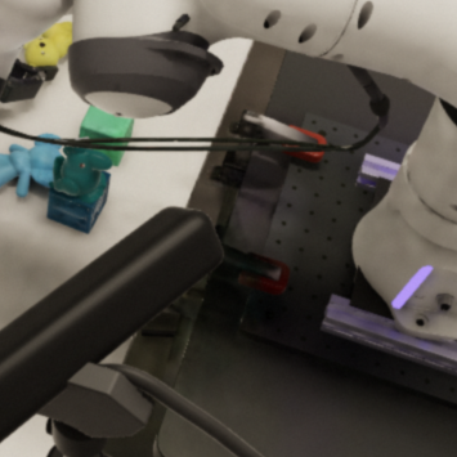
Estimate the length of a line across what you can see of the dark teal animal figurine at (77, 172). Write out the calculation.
True span ≈ 6.3 cm
Opposite edges: (53, 166), (105, 180)
Apparent span = √((105 − 53)² + (180 − 166)²) = 54 px
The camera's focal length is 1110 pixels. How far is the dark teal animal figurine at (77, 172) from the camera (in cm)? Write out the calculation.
Depth = focal length × true span ÷ apparent span = 1110 × 6.3 ÷ 54 = 129.5 cm
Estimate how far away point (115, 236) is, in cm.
128.6
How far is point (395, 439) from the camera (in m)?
1.05
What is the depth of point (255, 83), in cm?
232.0
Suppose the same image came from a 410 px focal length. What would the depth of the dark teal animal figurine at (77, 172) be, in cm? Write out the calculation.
Depth = focal length × true span ÷ apparent span = 410 × 6.3 ÷ 54 = 47.8 cm
